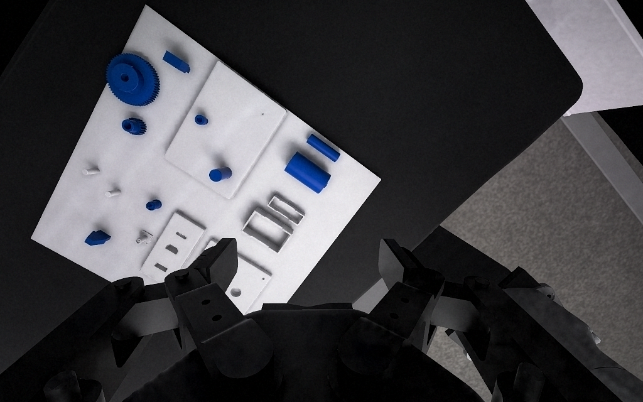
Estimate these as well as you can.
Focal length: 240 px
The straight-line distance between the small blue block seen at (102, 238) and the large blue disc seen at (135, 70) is 9.6 inches.
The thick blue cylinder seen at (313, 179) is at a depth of 12.7 inches.
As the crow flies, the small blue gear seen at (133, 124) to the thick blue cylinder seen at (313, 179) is 9.7 inches.
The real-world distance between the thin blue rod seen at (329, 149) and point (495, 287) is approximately 10.6 inches.
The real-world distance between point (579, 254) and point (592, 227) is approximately 6.1 inches.
